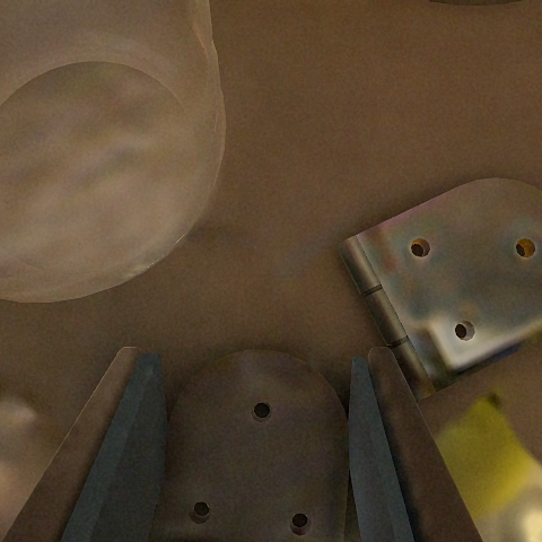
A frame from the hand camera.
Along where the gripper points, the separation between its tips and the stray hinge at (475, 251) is 1.8 centimeters.
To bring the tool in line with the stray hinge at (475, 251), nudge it right.
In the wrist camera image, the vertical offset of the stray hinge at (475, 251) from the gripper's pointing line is 2.2 centimeters up.
